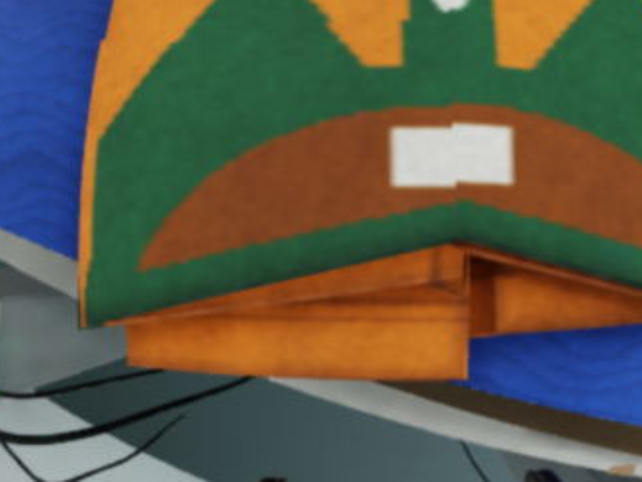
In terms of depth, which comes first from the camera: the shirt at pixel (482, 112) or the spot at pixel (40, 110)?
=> the shirt at pixel (482, 112)
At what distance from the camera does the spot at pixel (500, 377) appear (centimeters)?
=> 10.4 centimeters
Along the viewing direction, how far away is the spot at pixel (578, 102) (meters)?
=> 0.083 meters
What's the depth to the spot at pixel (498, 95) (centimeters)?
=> 8.6 centimeters
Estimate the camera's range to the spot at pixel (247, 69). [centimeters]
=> 9.5 centimeters
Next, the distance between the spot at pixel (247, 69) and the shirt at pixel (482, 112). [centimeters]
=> 5.1 centimeters
